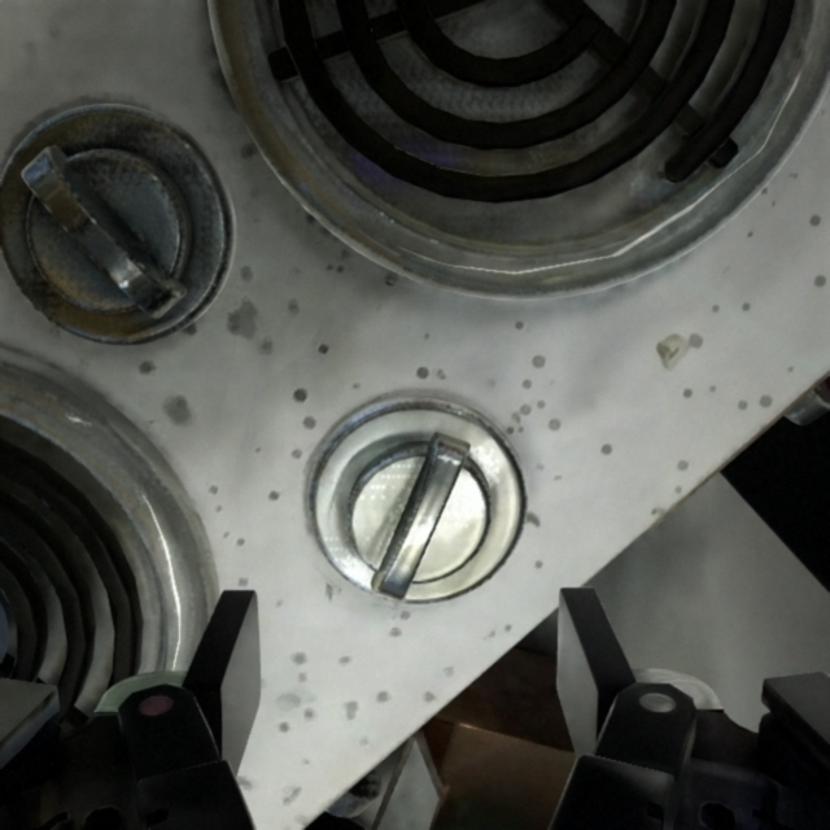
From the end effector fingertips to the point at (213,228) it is 4 inches.
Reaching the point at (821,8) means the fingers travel 3 inches to the right, 4 inches up and 2 inches forward.
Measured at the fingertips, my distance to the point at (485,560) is 2 inches.
